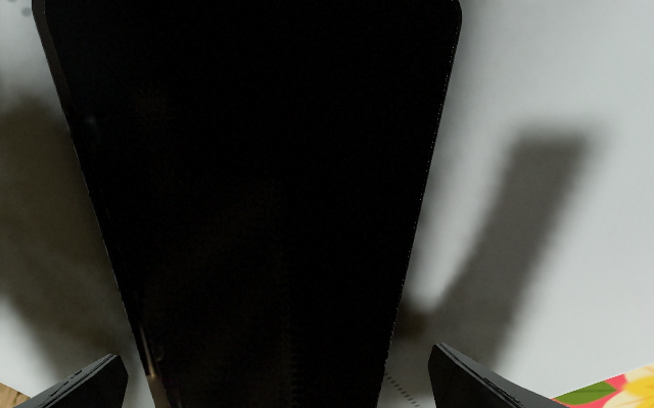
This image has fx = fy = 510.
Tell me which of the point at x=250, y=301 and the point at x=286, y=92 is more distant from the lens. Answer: the point at x=250, y=301
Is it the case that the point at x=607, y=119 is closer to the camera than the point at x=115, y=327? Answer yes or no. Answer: yes
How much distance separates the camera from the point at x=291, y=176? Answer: approx. 10.7 cm
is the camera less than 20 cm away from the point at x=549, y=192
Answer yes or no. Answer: yes
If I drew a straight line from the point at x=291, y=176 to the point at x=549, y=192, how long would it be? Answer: approx. 6.2 cm
